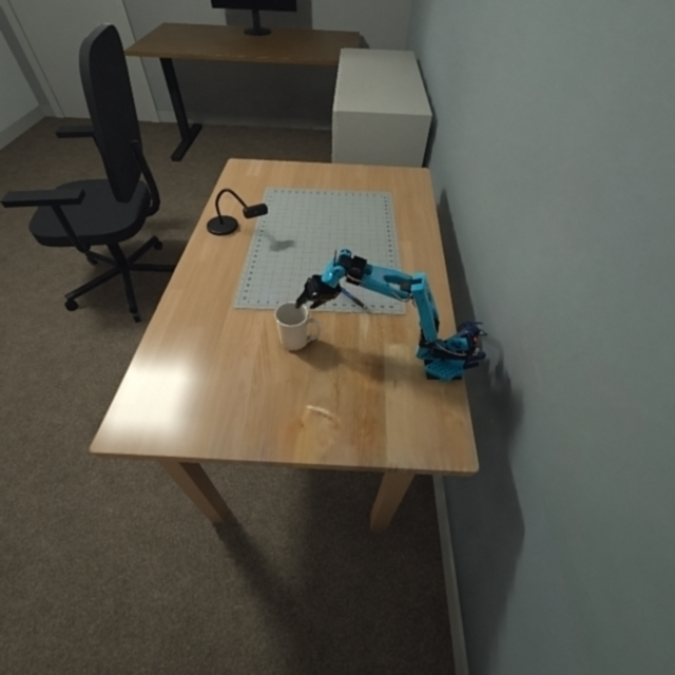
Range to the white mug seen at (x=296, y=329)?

Close to 84.8 cm.

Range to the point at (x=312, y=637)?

Close to 114.7 cm.

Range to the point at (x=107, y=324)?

Close to 191.3 cm.

